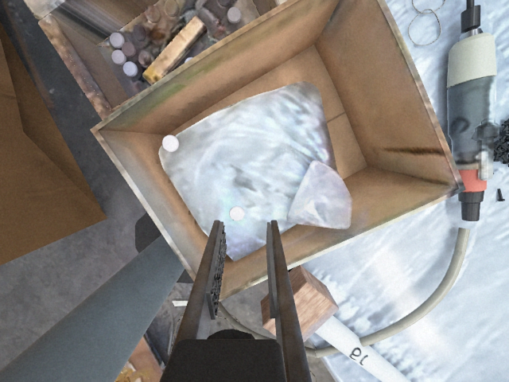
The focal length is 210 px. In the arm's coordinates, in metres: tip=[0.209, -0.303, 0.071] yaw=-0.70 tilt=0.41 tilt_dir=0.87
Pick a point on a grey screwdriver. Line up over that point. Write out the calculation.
Grey screwdriver: at (468, 103)
Going straight down, the gripper lands at: (249, 205)
Offset right in the image ≈ 0.266 m
Offset up in the image ≈ 0.116 m
Image right, in the arm's axes = (cos(yaw), sin(yaw)) = (cos(-0.70), sin(-0.70)) = (0.765, -0.644)
Image up, in the arm's axes = (-sin(yaw), cos(yaw)) = (0.644, 0.765)
Move = offset right × image right + offset up × image up = 0.266 × (0.765, -0.644) + 0.116 × (0.644, 0.765) = (0.278, -0.083) m
New position = tip + move = (0.209, -0.303) + (0.278, -0.083) = (0.487, -0.386) m
Length of the move = √(0.278² + (-0.083)²) = 0.290 m
Lined up already (within 0.02 m)? 0.290 ≥ 0.02, so no
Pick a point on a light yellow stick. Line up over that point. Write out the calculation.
Light yellow stick: at (184, 44)
Going straight down, the gripper lands at: (249, 205)
Offset right in the image ≈ -0.075 m
Offset up in the image ≈ 0.180 m
Image right, in the arm's axes = (cos(yaw), sin(yaw)) = (cos(-0.70), sin(-0.70)) = (0.765, -0.644)
Image up, in the arm's axes = (-sin(yaw), cos(yaw)) = (0.644, 0.765)
Move = offset right × image right + offset up × image up = -0.075 × (0.765, -0.644) + 0.180 × (0.644, 0.765) = (0.059, 0.186) m
New position = tip + move = (0.209, -0.303) + (0.059, 0.186) = (0.268, -0.117) m
Length of the move = √(0.059² + 0.186²) = 0.195 m
Lined up already (within 0.02 m)? 0.195 ≥ 0.02, so no
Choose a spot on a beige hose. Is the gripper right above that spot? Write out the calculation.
Beige hose: at (458, 263)
Going straight down, the gripper lands at: (249, 205)
Offset right in the image ≈ 0.296 m
Offset up in the image ≈ -0.098 m
Image right, in the arm's axes = (cos(yaw), sin(yaw)) = (cos(-0.70), sin(-0.70)) = (0.765, -0.644)
Image up, in the arm's axes = (-sin(yaw), cos(yaw)) = (0.644, 0.765)
Move = offset right × image right + offset up × image up = 0.296 × (0.765, -0.644) + (-0.098) × (0.644, 0.765) = (0.163, -0.266) m
New position = tip + move = (0.209, -0.303) + (0.163, -0.266) = (0.372, -0.569) m
Length of the move = √(0.163² + (-0.266)²) = 0.312 m
Lined up (within 0.02 m)? 0.312 ≥ 0.02, so no
